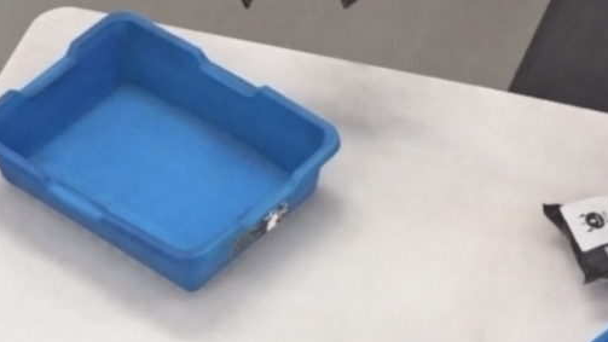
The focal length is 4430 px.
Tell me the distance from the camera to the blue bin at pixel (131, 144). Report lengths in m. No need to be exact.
4.5 metres
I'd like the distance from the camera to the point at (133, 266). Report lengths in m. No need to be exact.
4.4 metres
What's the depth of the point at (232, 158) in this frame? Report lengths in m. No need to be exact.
4.5 metres
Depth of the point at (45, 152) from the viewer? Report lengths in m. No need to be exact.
4.5 metres
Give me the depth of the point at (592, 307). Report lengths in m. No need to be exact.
4.3 metres
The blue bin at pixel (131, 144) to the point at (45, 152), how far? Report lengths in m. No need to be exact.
0.1 metres
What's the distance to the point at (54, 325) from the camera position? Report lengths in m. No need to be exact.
4.4 metres
